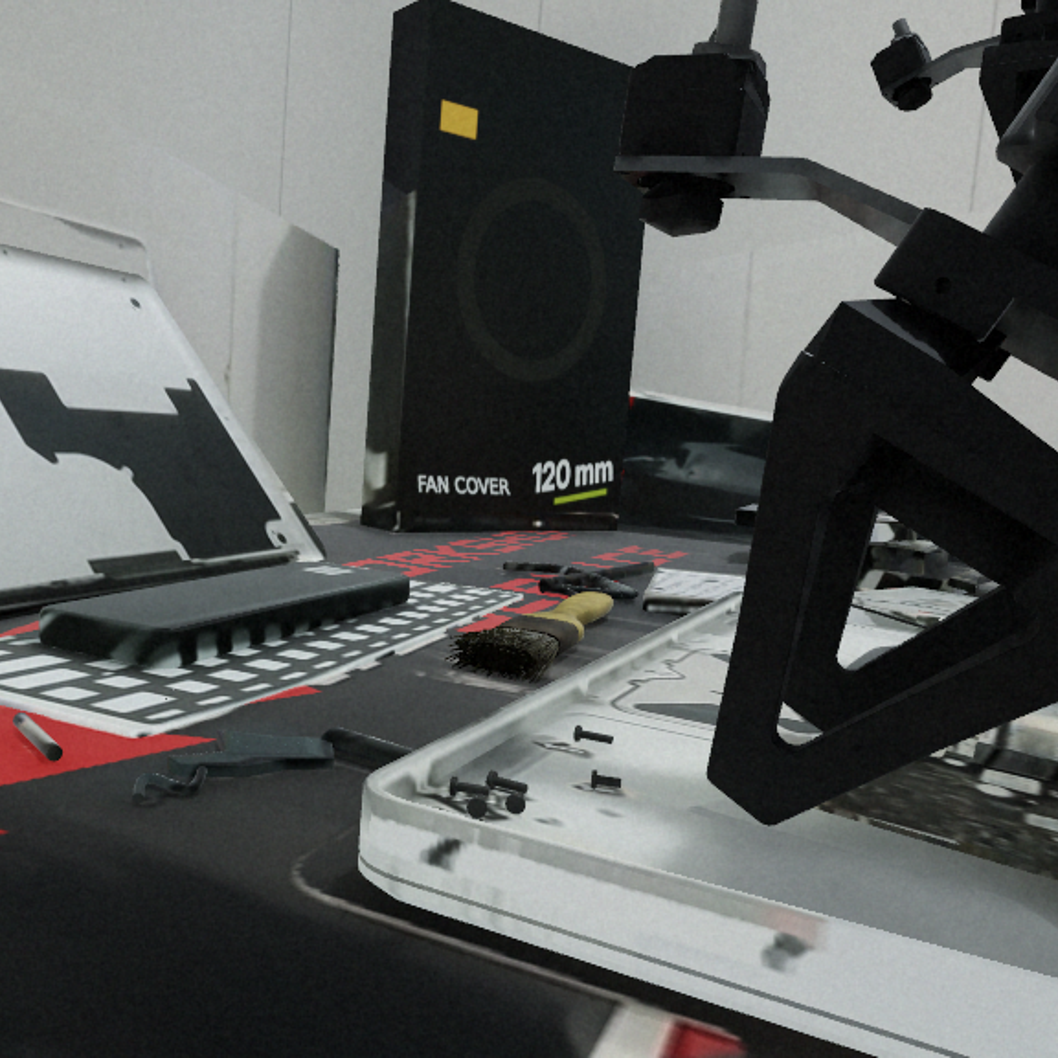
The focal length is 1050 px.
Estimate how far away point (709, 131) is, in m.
0.213
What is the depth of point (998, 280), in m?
0.156
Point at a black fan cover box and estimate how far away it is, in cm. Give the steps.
Location: (485, 315)
Endpoints: (492, 532), (524, 27)
Apparent size = √((524 − 492)² + (532 − 27)²) = 506 px
Actual size ≈ 38.5 cm
Distance from the camera = focal length × actual size ÷ apparent size = 1050 × 38.5 ÷ 506 = 79.9 cm
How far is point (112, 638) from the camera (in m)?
0.341
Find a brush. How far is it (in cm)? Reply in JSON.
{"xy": [506, 641], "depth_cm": 36.7}
